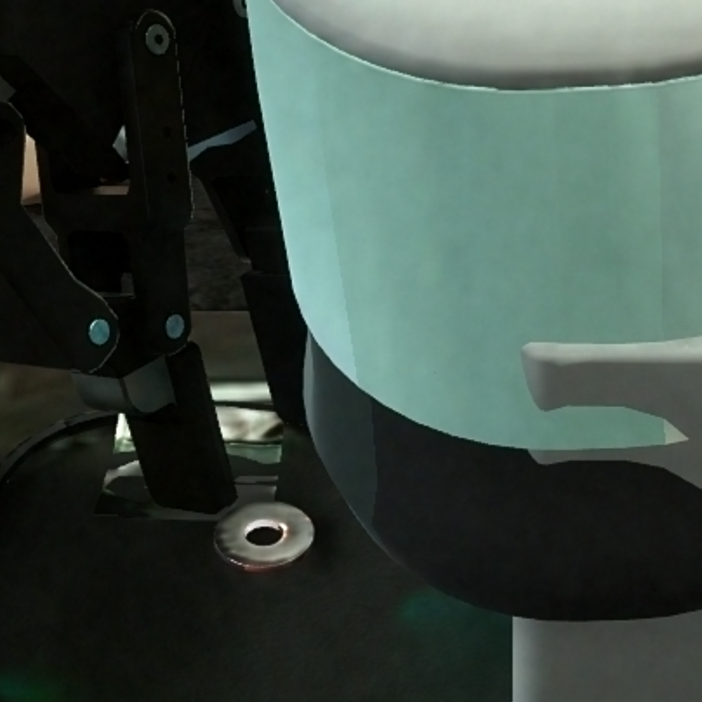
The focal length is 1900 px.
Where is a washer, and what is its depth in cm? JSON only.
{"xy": [231, 541], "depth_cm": 42.5}
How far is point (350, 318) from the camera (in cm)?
24.5
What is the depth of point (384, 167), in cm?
22.5
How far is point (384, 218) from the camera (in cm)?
22.9
